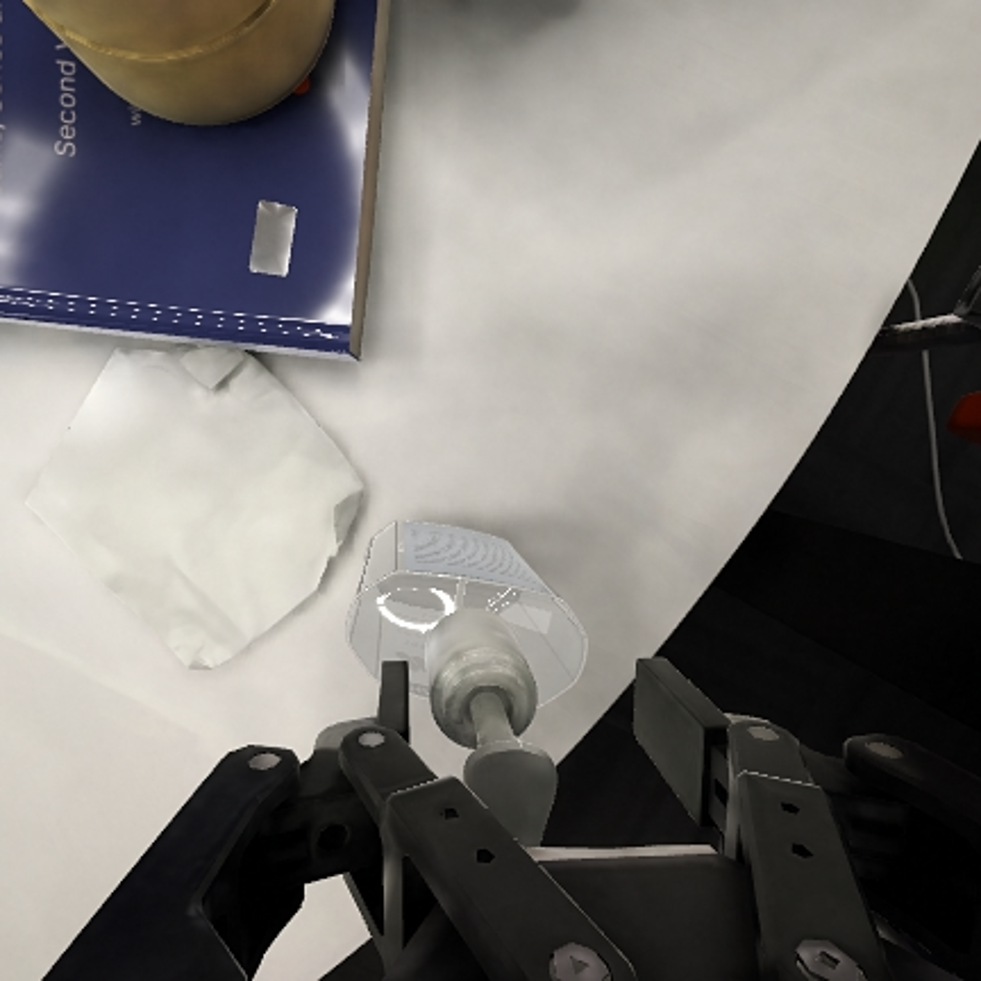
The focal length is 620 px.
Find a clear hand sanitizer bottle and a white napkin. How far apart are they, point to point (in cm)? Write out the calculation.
Clear hand sanitizer bottle: pixel (459, 602), depth ≈ 18.3 cm
White napkin: pixel (187, 498), depth ≈ 28.1 cm
Gap in the image plane ≈ 12.1 cm
Depth gap = 28.1 − 18.3 = 9.8 cm
Distance = √(gap in the image plane² + depth gap²) = √(12.1² + 9.8²) = 15.6 cm
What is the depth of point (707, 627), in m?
1.069
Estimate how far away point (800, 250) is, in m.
0.276
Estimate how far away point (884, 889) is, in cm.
10.7
